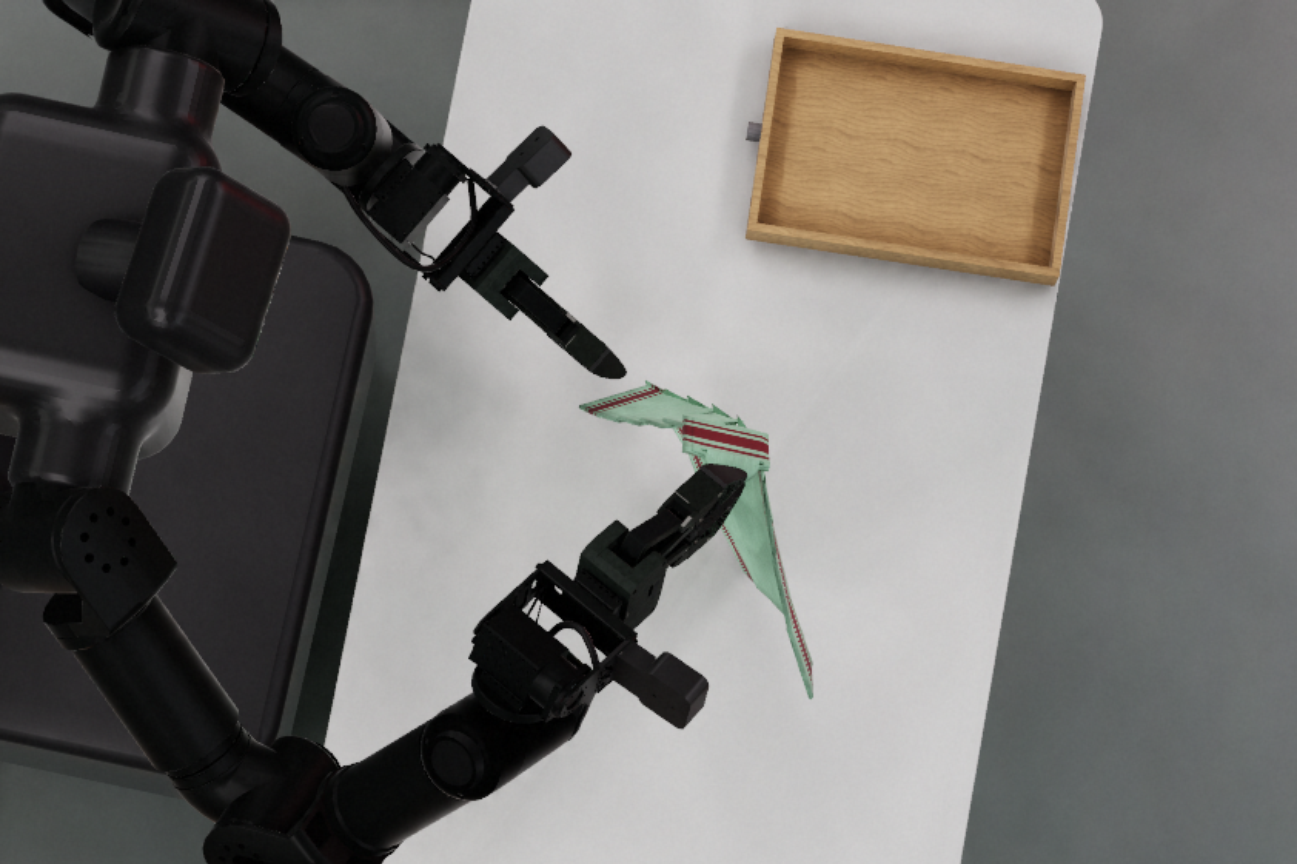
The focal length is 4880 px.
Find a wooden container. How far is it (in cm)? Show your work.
Pixel: (918, 191)
Endpoints: (747, 131), (1071, 180)
Size in pixels = √((1071 − 747)² + (180 − 131)²) = 328 px
Actual size ≈ 31.3 cm
Distance = focal length × actual size / size in pixels = 4880 × 31.3 / 328 = 465.7 cm
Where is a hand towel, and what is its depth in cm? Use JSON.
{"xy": [717, 435], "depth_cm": 407.2}
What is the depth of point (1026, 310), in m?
4.64
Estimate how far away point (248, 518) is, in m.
5.01
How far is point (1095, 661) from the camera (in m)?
5.39
